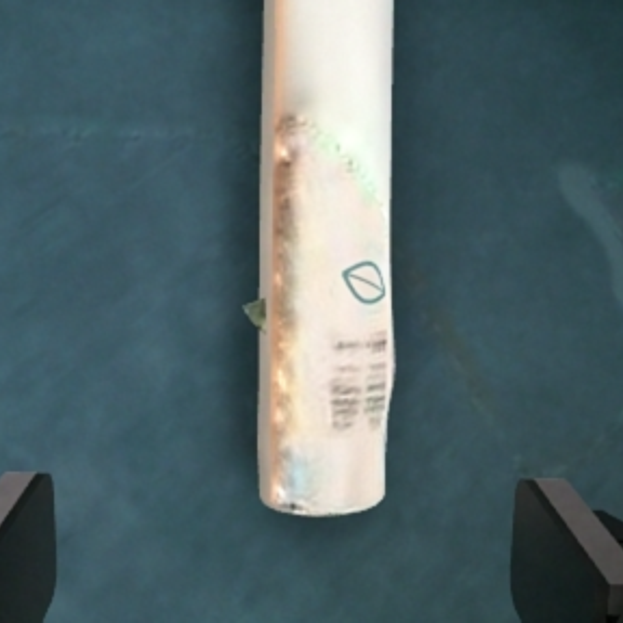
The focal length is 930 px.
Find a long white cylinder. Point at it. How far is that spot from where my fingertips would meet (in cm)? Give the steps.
Where the fingertips would meet: pixel (282, 525), depth ≈ 15.3 cm
Long white cylinder: pixel (349, 327), depth ≈ 25.8 cm
Forward = object depth − fingertip depth = 25.8 − 15.3 = 10.5 cm
Right of the fingertips ≈ 2.1 cm
Down from the fingertips ≈ -3.1 cm
Straight-line distance = √(forward² + right² + down²) = √(10.5² + 2.1² + (-3.1)²) = 11.1 cm
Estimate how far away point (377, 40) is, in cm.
25.7
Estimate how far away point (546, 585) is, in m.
0.132
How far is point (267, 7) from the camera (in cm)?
26.4
